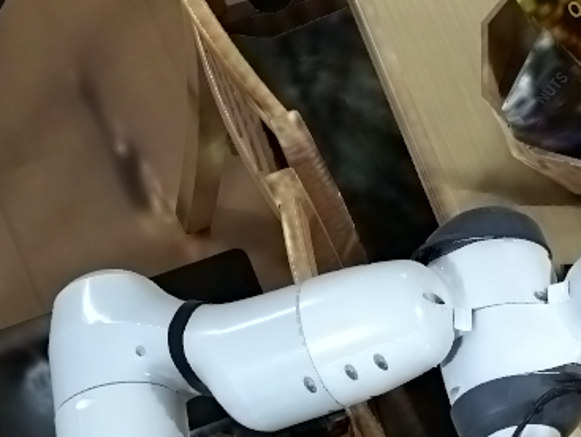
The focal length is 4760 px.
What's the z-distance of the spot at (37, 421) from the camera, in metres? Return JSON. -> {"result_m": 4.42}
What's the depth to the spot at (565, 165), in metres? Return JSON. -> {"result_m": 4.49}
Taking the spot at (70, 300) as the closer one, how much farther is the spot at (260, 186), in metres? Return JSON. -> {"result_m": 0.92}
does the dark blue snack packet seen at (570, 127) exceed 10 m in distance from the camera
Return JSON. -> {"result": false}
